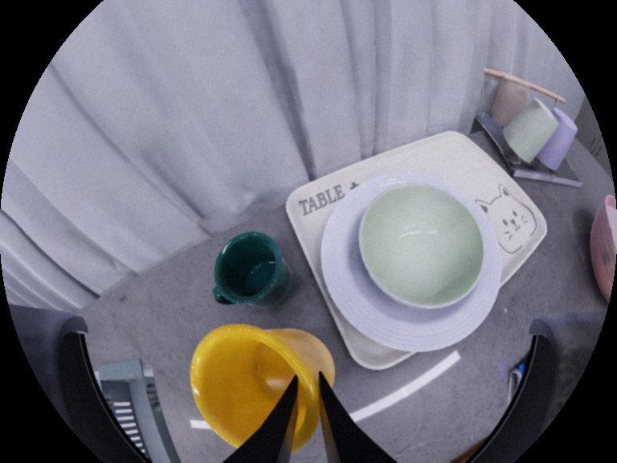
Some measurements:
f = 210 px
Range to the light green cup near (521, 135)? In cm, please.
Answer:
21.2 centimetres
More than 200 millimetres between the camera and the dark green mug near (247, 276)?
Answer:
yes
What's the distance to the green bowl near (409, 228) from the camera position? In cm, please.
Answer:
24.8 centimetres
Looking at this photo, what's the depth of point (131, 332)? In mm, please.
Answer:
268 millimetres
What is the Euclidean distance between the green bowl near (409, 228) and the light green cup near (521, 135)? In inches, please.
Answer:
11.9 inches
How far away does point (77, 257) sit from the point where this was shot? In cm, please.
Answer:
23.7 centimetres
